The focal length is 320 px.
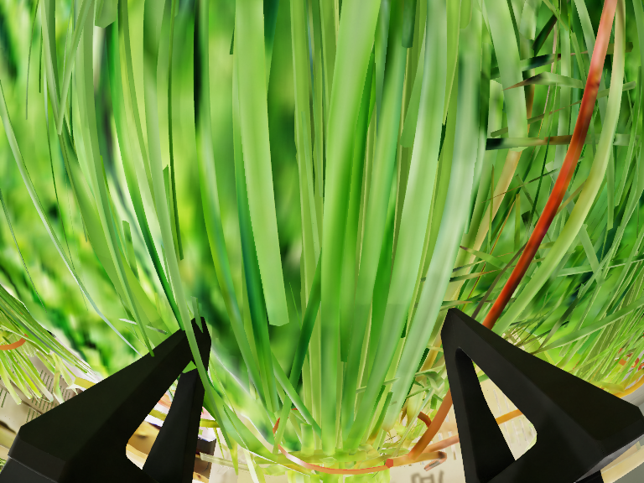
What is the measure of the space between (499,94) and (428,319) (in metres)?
0.088

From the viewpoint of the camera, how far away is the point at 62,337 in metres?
0.154

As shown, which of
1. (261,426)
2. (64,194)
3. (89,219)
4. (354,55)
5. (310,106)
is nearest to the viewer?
(354,55)

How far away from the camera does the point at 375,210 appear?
0.075 metres

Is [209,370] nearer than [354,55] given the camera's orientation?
No

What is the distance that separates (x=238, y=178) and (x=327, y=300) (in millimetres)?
34

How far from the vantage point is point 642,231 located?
85 mm

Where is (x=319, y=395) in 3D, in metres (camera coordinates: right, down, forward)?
(-0.001, 0.071, 0.134)

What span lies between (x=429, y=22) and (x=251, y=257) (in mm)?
71

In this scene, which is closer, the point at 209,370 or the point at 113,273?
the point at 113,273

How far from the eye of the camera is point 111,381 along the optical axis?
61 millimetres

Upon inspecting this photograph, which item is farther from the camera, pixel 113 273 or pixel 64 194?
pixel 64 194

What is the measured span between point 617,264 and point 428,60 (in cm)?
12.6

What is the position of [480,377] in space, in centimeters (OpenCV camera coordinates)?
(7.8, 6.7, 13.3)

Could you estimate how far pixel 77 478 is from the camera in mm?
34

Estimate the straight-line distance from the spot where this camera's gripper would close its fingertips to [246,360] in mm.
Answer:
34

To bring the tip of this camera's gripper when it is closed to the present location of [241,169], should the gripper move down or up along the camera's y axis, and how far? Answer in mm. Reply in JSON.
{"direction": "up", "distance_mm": 46}

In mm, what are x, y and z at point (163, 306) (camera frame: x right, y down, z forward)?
(-89, 37, 161)

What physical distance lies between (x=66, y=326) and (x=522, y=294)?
249 mm

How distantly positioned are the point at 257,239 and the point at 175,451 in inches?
3.05

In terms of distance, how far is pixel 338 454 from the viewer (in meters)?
0.132

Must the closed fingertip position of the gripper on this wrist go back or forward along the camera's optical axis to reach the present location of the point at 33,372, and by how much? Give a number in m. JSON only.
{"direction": "forward", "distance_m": 0.077}

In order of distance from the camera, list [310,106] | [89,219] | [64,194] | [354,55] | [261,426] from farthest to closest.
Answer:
[261,426] → [64,194] → [310,106] → [89,219] → [354,55]

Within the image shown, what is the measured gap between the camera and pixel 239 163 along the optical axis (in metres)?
0.064

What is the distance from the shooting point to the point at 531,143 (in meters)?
0.091

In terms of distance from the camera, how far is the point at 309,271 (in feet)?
0.354

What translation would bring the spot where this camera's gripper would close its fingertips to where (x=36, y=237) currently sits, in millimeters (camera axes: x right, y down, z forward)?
(-156, -33, 13)
